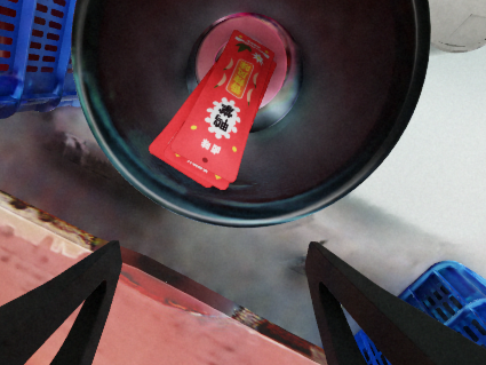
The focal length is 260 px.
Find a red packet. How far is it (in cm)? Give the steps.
Location: (229, 100)
Edges: (202, 89), (253, 117)
Span in the image = √((253 − 202)² + (117 − 89)²) = 58 px
Real span ≈ 6.6 cm
Distance = focal length × real span / span in the image = 260 × 6.6 / 58 = 29.6 cm
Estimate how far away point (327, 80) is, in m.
0.316
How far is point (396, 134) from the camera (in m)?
0.184
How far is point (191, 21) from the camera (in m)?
0.360
